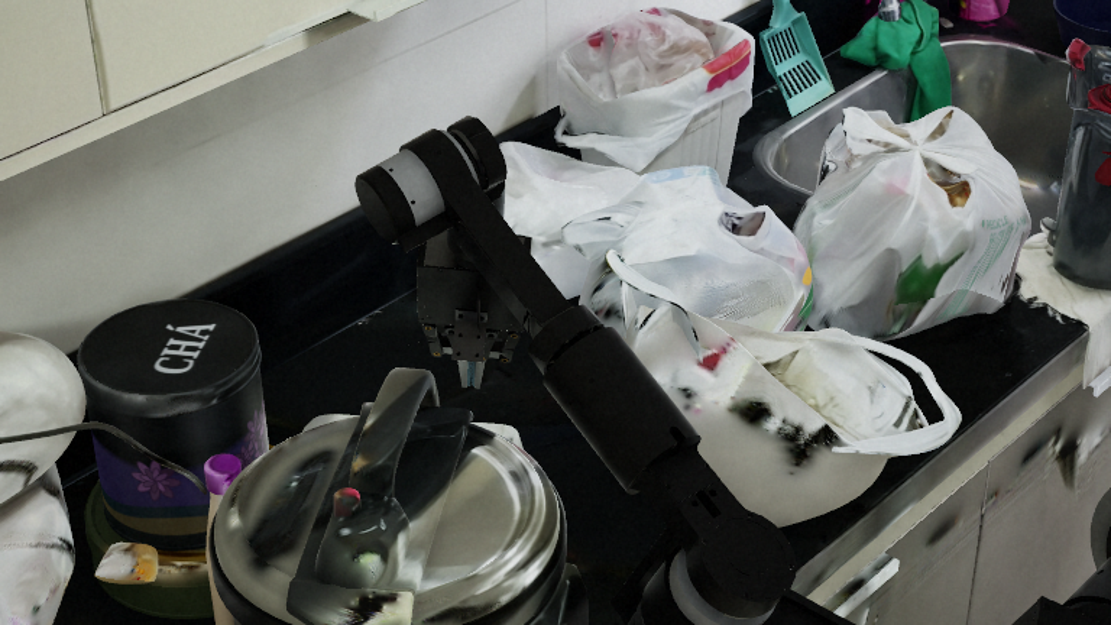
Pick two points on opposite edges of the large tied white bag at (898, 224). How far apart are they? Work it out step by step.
True size ≈ 23.2 cm
Opposite edges: (794, 223), (1031, 226)
Size in the image = sqrt((1031 - 794)^2 + (226 - 223)^2) = 237 px
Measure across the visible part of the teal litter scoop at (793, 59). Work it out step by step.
True size ≈ 12.9 cm
Opposite edges: (774, 8), (811, 105)
Size in the image = sqrt((811 - 774)^2 + (105 - 8)^2) = 104 px
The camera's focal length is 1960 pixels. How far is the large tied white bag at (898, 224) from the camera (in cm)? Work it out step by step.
Depth = focal length * true size / size in the image = 1960 * 23.2 / 237 = 191.9 cm
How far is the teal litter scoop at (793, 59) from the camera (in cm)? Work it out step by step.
Depth = focal length * true size / size in the image = 1960 * 12.9 / 104 = 243.1 cm
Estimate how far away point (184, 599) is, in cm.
164.1
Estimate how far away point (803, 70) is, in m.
2.445
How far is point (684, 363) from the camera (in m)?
1.652
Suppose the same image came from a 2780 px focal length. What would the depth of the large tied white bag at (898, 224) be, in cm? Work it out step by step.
Depth = focal length * true size / size in the image = 2780 * 23.2 / 237 = 272.1 cm
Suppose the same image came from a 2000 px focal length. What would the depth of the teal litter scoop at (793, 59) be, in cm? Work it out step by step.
Depth = focal length * true size / size in the image = 2000 * 12.9 / 104 = 248.1 cm
